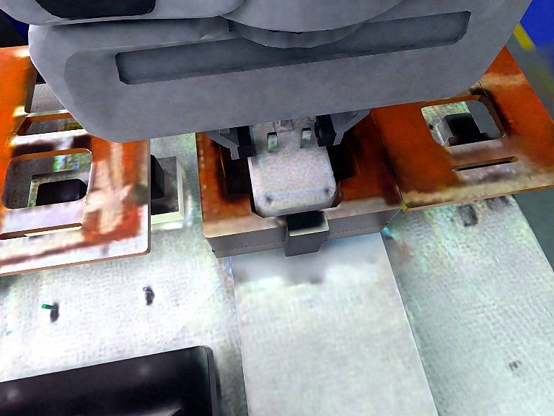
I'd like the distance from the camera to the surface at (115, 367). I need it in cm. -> 20.0 centimeters
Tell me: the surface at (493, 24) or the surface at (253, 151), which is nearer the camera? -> the surface at (493, 24)
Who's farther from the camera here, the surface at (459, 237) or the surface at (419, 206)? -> the surface at (459, 237)
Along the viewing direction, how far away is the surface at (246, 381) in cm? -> 20.7 centimeters
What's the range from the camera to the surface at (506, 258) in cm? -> 25.8 centimeters
